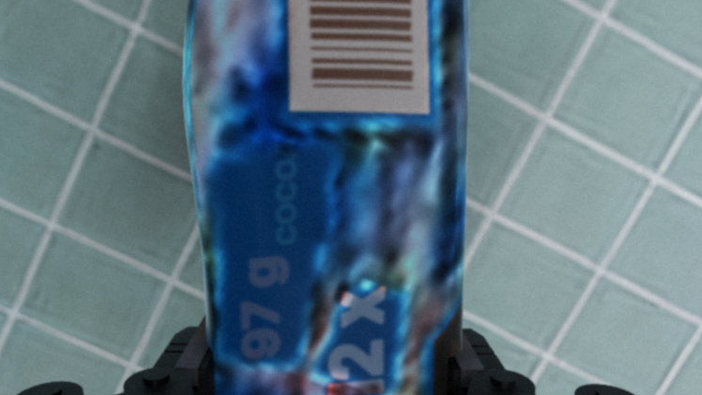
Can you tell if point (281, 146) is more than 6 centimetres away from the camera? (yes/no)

yes

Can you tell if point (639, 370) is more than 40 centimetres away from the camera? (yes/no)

no

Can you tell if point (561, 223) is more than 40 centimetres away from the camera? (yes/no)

no

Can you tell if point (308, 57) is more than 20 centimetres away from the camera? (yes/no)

no

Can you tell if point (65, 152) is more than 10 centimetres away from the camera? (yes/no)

yes

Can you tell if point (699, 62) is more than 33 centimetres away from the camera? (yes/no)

no

